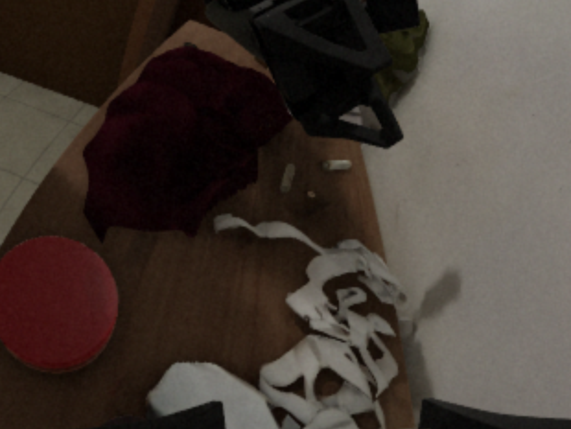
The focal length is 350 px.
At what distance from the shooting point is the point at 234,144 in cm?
43.7

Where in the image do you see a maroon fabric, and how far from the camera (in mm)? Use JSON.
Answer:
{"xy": [174, 146], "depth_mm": 386}

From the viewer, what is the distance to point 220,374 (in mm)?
253

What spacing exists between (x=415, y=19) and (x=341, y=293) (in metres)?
0.291

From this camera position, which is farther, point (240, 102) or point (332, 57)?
point (240, 102)

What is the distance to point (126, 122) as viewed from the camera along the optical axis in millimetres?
374

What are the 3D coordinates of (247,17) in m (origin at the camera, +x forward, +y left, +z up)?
(0.204, 0.027, 0.129)

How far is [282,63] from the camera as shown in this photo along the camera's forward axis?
217 millimetres

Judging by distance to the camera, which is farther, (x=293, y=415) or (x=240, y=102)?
(x=240, y=102)

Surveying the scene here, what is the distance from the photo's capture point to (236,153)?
42.8cm

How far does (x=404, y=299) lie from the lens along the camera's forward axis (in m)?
0.402

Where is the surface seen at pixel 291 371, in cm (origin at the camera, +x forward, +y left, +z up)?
(29.2, -0.4, -14.0)

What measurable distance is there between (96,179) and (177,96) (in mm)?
152

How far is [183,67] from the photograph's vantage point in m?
0.468

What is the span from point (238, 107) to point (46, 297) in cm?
35.3

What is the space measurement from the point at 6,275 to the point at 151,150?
209 mm

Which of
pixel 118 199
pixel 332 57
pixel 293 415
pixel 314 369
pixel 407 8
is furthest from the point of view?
pixel 118 199

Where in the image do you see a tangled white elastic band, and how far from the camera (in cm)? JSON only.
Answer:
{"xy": [312, 415], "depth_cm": 26.7}

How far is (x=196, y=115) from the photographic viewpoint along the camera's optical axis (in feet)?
1.357
